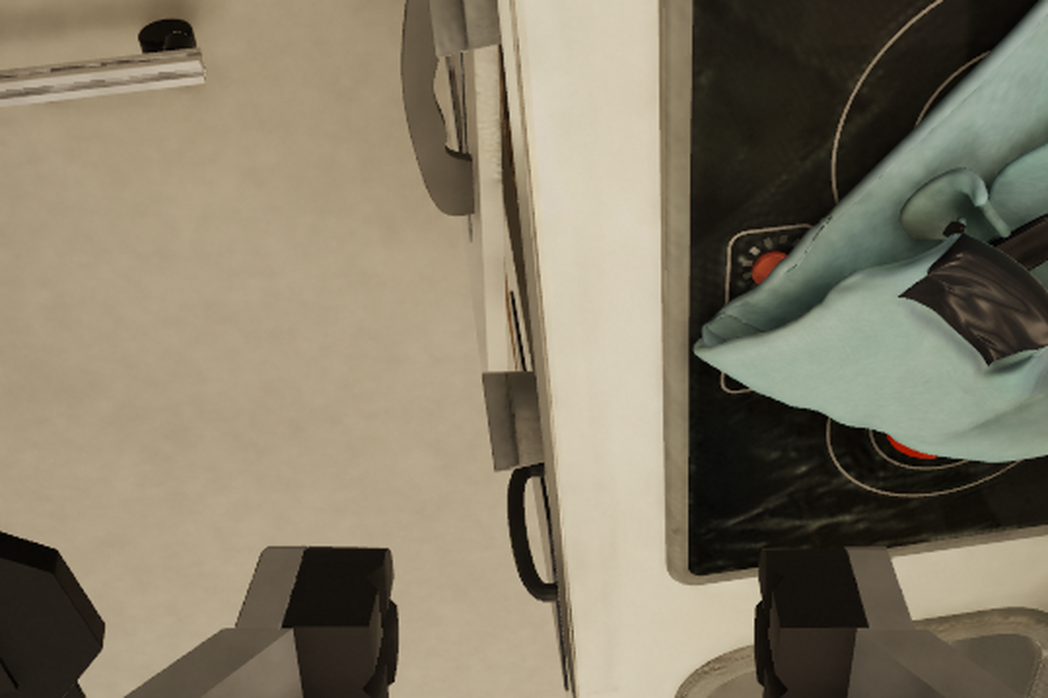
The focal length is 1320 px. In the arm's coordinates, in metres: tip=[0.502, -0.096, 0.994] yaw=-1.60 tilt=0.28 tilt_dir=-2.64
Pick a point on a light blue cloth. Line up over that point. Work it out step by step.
Light blue cloth: at (1006, 245)
Going straight down, the gripper lands: above the image
Gap right in the image ~ 0.159 m
Gap up in the image ~ -0.116 m
Image right, in the arm's axes = (cos(yaw), sin(yaw)) = (cos(-1.60), sin(-1.60)) = (-0.029, -1.000)
Image up, in the arm's axes = (-sin(yaw), cos(yaw)) = (1.000, -0.029)
Move = gap right * image right + gap up * image up = 0.159 * (-0.029, -1.000) + (-0.116) * (1.000, -0.029) = (-0.121, -0.156) m
Target = tip + move = (0.502, -0.096) + (-0.121, -0.156) = (0.381, -0.252) m
Distance to move = sqrt((-0.121)**2 + (-0.156)**2) = 0.197 m
Already lined up (within 0.02 m)? 0.197 >= 0.02, so no
